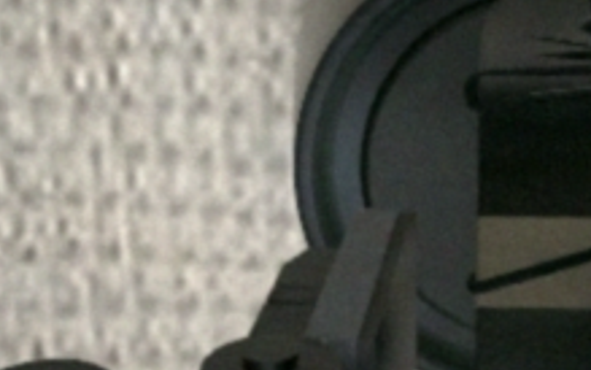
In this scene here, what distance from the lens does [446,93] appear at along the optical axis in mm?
208

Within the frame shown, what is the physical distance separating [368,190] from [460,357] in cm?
3.4

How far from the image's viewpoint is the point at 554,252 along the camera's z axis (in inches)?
5.66

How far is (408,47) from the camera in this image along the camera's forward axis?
0.682ft

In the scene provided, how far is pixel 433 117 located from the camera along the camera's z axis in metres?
0.21

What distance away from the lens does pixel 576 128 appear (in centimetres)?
14.1

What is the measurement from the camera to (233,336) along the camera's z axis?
0.954 ft

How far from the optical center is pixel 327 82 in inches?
8.30

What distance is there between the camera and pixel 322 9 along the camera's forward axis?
232mm

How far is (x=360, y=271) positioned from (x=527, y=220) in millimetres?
19

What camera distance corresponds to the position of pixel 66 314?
0.29m

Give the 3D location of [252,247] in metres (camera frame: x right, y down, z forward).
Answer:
(-0.009, 0.013, 0.284)

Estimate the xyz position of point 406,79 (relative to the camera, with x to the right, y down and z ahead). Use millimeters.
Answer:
(17, -16, 208)

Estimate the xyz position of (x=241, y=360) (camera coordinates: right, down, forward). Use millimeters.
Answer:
(-4, 15, 119)
